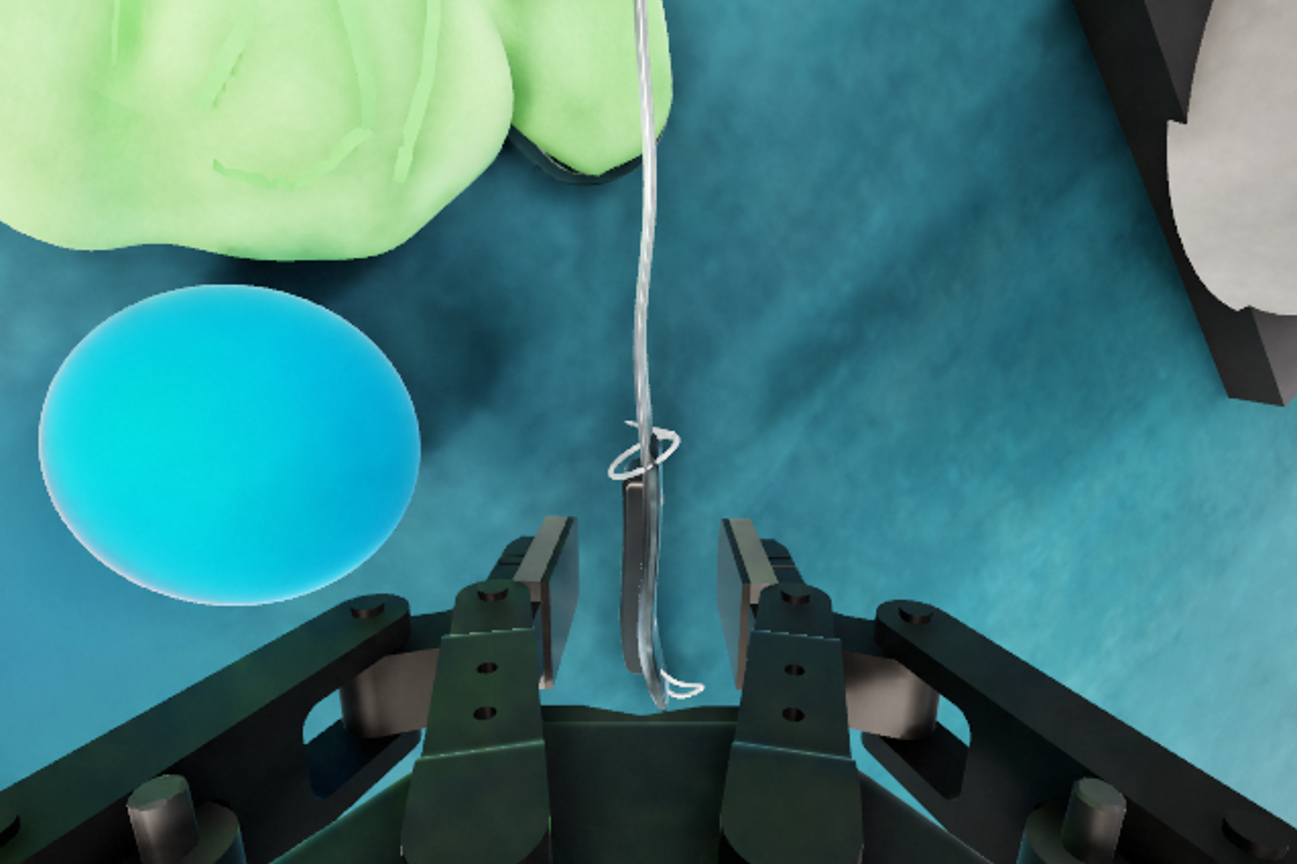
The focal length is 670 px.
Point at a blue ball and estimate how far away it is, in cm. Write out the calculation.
Pixel: (293, 452)
Edges: (229, 285), (229, 605)
Span in the image = 605 - 285 = 320 px
Physical span ≈ 5.7 cm
Depth = focal length × physical span / span in the image = 670 × 5.7 / 320 = 11.9 cm
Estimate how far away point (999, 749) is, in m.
0.087
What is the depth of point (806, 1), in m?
0.176
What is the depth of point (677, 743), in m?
0.079
